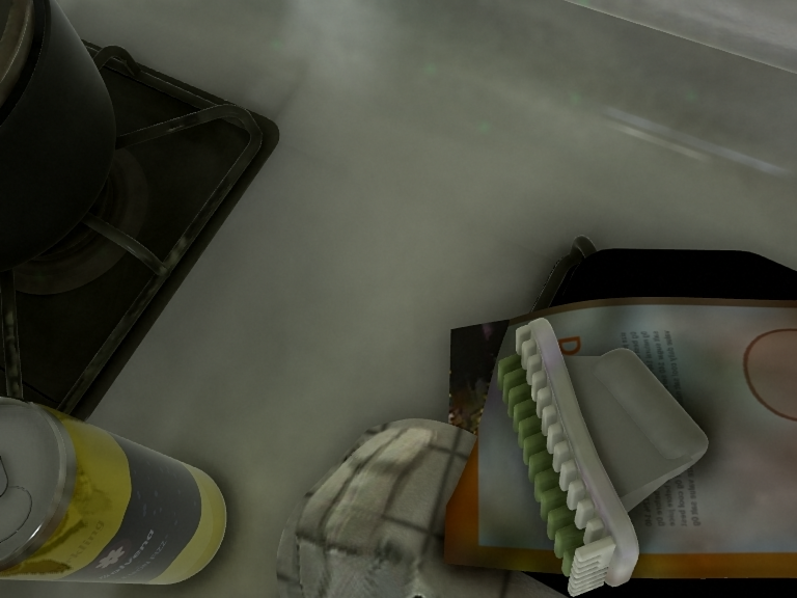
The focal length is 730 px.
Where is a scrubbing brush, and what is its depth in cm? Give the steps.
Location: (596, 467)
Opposite edges: (529, 468), (688, 415)
Span in the image = sqrt((688 - 529)^2 + (468 - 415)^2) = 168 px
Physical span: about 6.2 cm
Depth = focal length * physical span / span in the image = 730 * 6.2 / 168 = 26.9 cm
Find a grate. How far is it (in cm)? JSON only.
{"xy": [255, 136], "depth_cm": 43.5}
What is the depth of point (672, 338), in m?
0.293
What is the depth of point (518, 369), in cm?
30.3
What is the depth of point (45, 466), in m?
0.229
